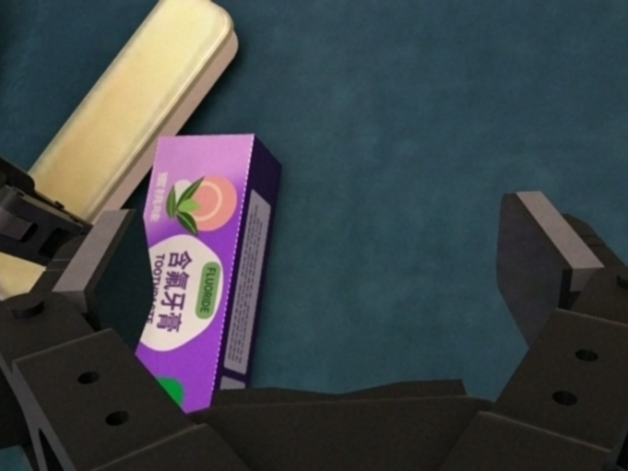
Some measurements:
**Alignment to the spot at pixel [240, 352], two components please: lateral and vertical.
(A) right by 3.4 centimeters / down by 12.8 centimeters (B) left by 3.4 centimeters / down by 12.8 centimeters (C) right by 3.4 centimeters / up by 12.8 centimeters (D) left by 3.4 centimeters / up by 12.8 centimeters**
B

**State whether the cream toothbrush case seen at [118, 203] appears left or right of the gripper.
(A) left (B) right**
A

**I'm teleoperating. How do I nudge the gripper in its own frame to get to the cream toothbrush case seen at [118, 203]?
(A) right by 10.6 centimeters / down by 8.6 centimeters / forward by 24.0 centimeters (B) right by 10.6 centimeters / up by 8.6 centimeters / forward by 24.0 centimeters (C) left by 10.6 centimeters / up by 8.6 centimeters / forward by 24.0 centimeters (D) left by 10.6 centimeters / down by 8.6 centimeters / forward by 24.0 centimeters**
D

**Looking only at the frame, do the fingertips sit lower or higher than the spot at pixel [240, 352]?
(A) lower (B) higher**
B

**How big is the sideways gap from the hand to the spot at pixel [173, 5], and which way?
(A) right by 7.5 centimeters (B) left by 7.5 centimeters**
B

